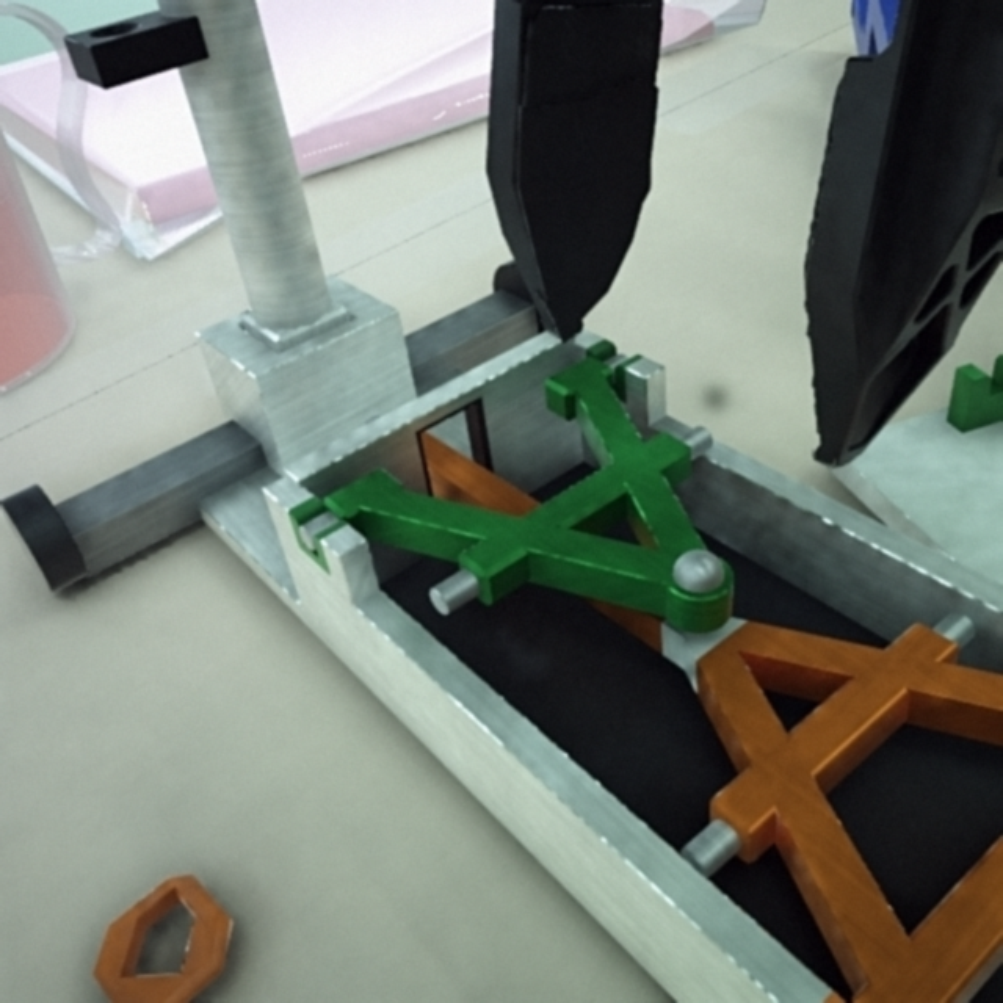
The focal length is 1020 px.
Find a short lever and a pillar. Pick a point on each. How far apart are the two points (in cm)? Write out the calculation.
Short lever: at (428, 525), depth: about 17.8 cm
Pillar: at (238, 133), depth: about 21.1 cm
Offset in the image plane: about 9.1 cm
Depth offset = 21.1 - 17.8 = 3.3 cm
Distance = sqrt(offset in the image plane^2 + depth offset^2) = sqrt(9.1^2 + 3.3^2) = 9.7 cm
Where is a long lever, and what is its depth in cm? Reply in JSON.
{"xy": [811, 760], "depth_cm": 14.5}
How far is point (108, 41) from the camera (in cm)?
18.9
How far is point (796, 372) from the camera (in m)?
0.274
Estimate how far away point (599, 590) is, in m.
0.169
